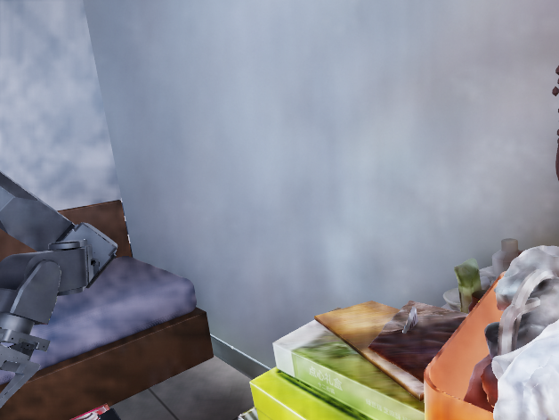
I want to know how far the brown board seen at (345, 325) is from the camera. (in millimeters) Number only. 560
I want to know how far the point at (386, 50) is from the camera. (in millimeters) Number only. 1063
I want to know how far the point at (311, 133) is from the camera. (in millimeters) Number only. 1351
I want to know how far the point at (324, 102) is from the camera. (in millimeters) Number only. 1275
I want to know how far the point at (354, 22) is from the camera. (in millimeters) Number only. 1125
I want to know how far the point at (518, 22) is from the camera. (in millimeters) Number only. 814
